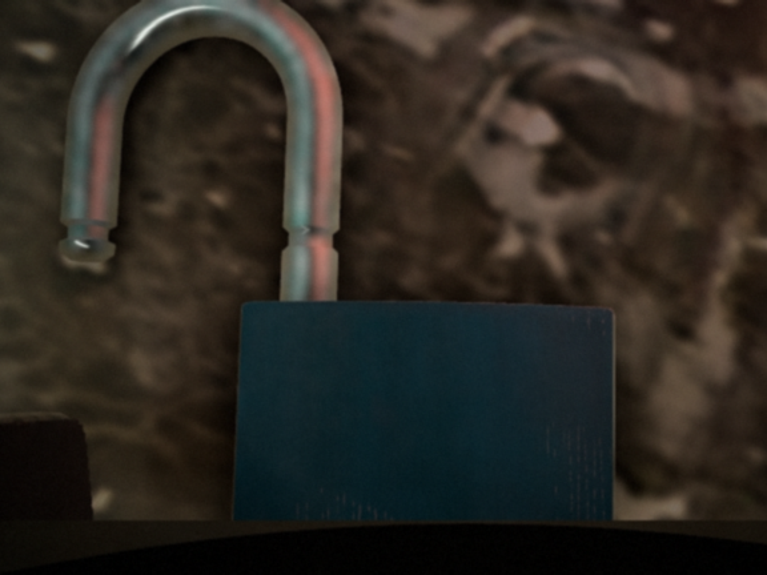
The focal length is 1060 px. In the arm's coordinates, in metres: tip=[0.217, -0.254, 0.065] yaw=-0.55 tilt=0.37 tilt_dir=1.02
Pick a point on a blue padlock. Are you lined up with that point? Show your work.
Blue padlock: pixel (449, 413)
Where the gripper would land: (432, 481)
Gap right in the picture ≈ 0.002 m
Gap up in the picture ≈ 0.006 m
Picture right, in the arm's axes = (cos(yaw), sin(yaw)) = (cos(-0.55), sin(-0.55)) = (0.853, -0.523)
Picture up, in the arm's axes = (-sin(yaw), cos(yaw)) = (0.523, 0.853)
Move = gap right * picture right + gap up * picture up = 0.002 * (0.853, -0.523) + 0.006 * (0.523, 0.853) = (0.005, 0.004) m
Goal = tip + move = (0.217, -0.254) + (0.005, 0.004) = (0.222, -0.250) m
Length of the move = sqrt(0.005^2 + 0.004^2) = 0.006 m
Lined up (within 0.02 m)? 0.006 < 0.02, so yes
